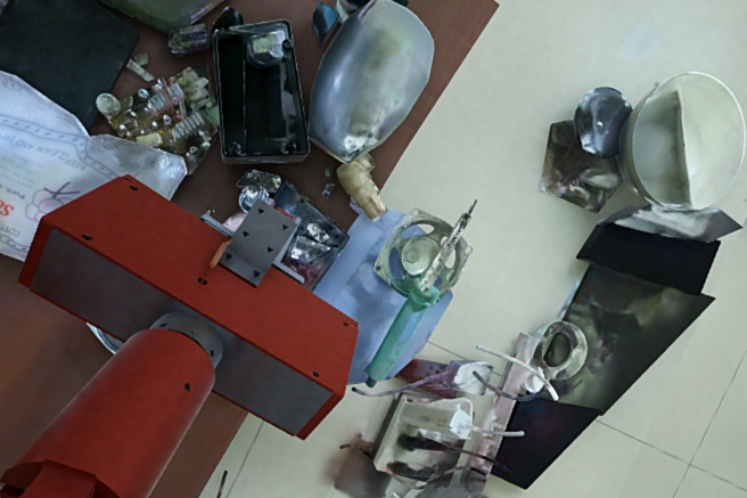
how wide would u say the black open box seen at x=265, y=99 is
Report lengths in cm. ~6.7 centimetres
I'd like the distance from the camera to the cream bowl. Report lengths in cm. ~70.2 centimetres
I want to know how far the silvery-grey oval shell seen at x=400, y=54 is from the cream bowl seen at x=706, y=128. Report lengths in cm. ~53.0 centimetres
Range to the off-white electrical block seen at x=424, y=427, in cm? ~64.1 centimetres
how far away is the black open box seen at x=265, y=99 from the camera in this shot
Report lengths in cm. ~44.4 centimetres
